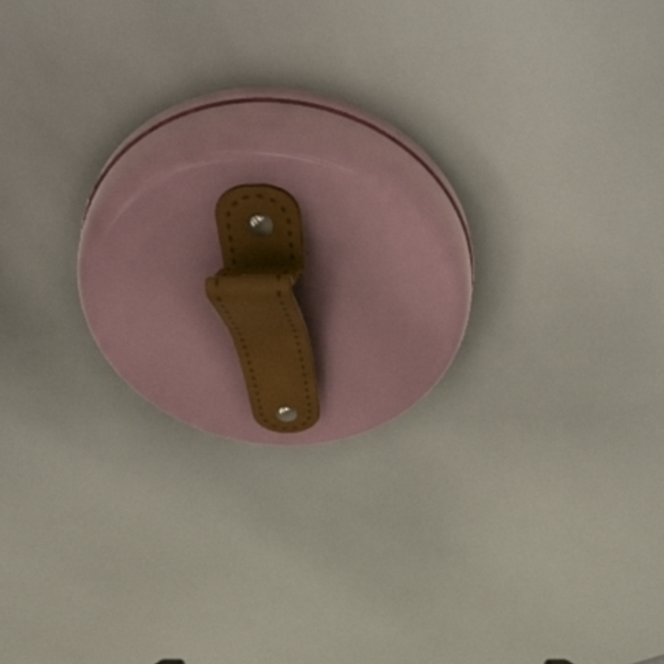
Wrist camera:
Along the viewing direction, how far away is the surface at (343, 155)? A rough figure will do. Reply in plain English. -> The depth is 0.18 m.
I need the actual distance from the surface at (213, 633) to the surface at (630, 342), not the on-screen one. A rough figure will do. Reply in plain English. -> Just about 0.25 m.
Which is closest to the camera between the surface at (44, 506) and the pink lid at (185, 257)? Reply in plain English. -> Should be the pink lid at (185, 257).
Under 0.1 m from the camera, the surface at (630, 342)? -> no
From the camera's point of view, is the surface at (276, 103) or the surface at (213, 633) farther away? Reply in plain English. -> That would be the surface at (213, 633).
